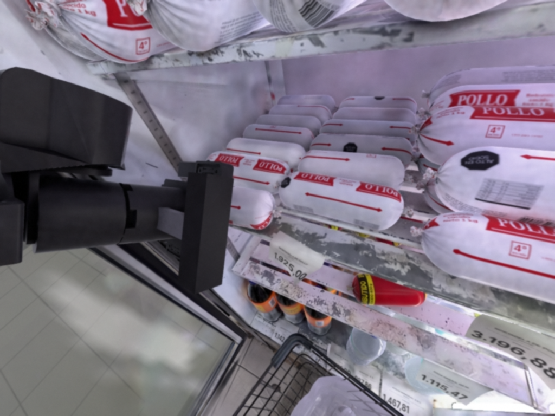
1. Now determine: the long white sausage at pixel (509, 186) or pixel (89, 165), which is farther from the camera? Answer in a sentence.
Comparing how far the long white sausage at pixel (509, 186) and pixel (89, 165) are from the camera, the farther is the long white sausage at pixel (509, 186).
2. Now determine: pixel (469, 248) or pixel (32, 120), which is farther from the camera? Answer in a sentence.
Comparing how far pixel (469, 248) and pixel (32, 120) are from the camera, the farther is pixel (469, 248).
3. Now determine: pixel (238, 394) or pixel (393, 103), which is farther from the camera? Answer in a sentence.
Comparing how far pixel (238, 394) and pixel (393, 103) are from the camera, the farther is pixel (238, 394).
4. Now determine: pixel (433, 44) or pixel (419, 164), which is farther from the camera? Answer in a sentence.
Comparing how far pixel (433, 44) and pixel (419, 164) are from the camera, the farther is pixel (419, 164).
5. What's the spatial distance between pixel (433, 44) and the long white sausage at pixel (509, 186)? A rough figure will do. Answer in a sentence.
The 3D distance between pixel (433, 44) and the long white sausage at pixel (509, 186) comes to 0.17 meters.
6. What's the spatial distance between pixel (32, 120) and pixel (89, 165)? A rough figure will do. Tell me briefly.
Straight-line distance, pixel (32, 120) to pixel (89, 165): 0.04 meters.
7. Pixel (469, 248) and pixel (393, 103): distance? A rough figure will do. Answer in a sentence.
The Euclidean distance from pixel (469, 248) to pixel (393, 103) measures 0.38 meters.
